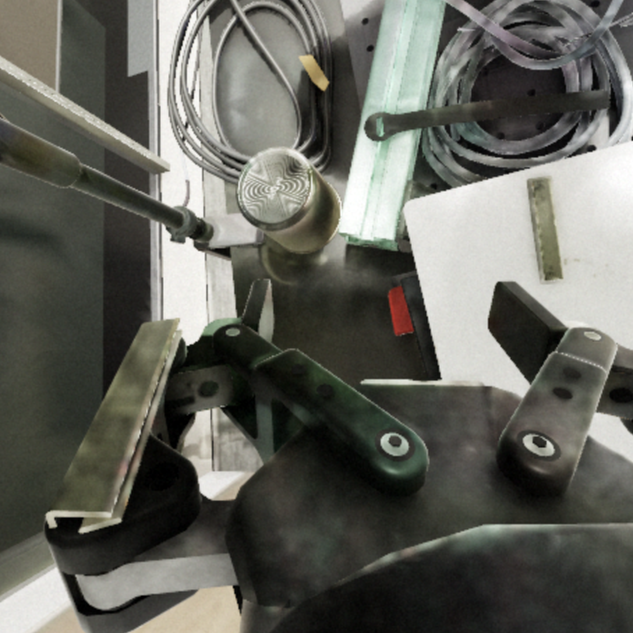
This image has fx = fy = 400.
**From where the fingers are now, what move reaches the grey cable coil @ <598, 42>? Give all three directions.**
16.0 centimeters right, 10.6 centimeters up, 15.4 centimeters forward.

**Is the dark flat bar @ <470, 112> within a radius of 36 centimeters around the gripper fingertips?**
Yes.

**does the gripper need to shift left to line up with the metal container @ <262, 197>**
Yes.

